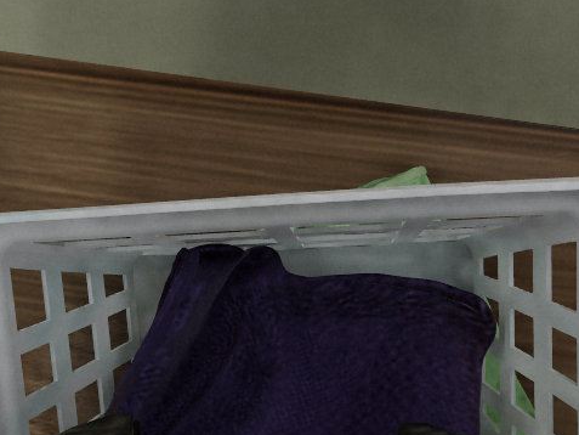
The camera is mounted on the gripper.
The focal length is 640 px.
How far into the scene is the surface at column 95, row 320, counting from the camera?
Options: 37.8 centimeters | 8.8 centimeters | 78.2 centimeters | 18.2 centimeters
18.2 centimeters
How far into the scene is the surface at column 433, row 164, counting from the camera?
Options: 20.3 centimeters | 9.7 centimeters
20.3 centimeters
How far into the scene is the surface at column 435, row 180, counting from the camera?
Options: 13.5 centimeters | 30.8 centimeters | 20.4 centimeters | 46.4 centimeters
20.4 centimeters
